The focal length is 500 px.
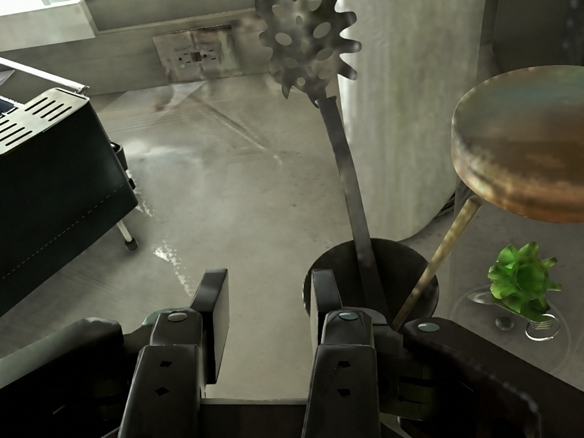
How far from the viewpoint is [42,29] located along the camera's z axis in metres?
0.806

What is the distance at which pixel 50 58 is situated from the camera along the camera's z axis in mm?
846

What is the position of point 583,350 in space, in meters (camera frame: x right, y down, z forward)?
(0.240, 0.109, 0.413)

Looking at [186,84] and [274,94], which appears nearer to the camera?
[274,94]

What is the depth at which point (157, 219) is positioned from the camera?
62.0 centimetres

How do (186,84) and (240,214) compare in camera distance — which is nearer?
(240,214)

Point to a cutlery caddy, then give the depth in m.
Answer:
(63, 202), 0.477 m

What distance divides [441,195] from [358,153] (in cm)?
10.5

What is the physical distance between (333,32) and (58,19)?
2.199 ft

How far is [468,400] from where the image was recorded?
11.2cm

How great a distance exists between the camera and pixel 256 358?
45.7cm

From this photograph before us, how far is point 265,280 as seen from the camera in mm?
521

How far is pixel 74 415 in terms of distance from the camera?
119 millimetres

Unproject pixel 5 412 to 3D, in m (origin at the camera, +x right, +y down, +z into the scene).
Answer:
(-0.054, 0.036, 0.092)

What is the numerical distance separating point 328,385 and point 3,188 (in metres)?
0.429

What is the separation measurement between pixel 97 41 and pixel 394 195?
1.960ft

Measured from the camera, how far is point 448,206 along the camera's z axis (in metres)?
0.541

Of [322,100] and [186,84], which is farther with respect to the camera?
[186,84]
